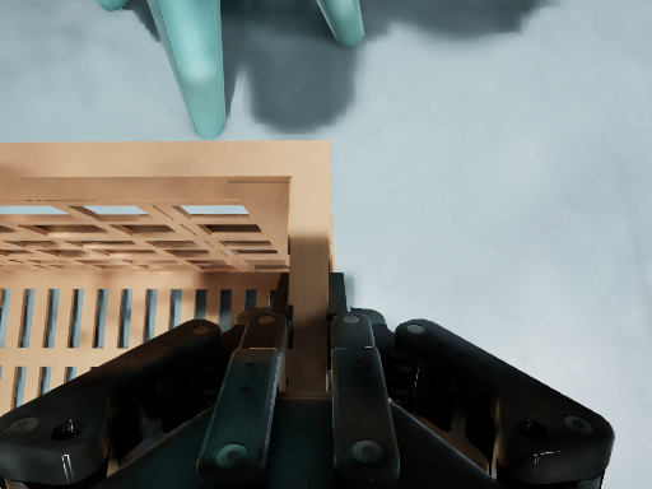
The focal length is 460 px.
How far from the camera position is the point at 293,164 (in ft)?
0.528

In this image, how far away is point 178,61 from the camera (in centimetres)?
38.4

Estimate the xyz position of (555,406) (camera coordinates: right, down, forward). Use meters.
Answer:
(0.050, 0.035, 0.101)

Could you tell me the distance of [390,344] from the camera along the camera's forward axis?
5.34 inches

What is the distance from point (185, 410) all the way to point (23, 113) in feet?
1.544

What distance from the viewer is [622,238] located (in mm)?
473

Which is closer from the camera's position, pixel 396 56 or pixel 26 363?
pixel 26 363

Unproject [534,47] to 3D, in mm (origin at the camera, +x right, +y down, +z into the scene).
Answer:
(229, -216, 511)

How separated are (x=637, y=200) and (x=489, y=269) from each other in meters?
0.176

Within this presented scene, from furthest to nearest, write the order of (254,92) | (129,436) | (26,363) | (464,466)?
(254,92), (26,363), (129,436), (464,466)

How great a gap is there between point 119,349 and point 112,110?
0.243 metres

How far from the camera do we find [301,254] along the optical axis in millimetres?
155

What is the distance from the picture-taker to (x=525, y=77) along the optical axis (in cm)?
50.4

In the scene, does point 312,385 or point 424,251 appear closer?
point 312,385

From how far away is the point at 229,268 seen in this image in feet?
1.344

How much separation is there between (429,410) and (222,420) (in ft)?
0.220

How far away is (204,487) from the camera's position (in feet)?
0.262

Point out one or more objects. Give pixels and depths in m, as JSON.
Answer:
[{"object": "orange crate", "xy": [54, 254], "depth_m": 0.340}]
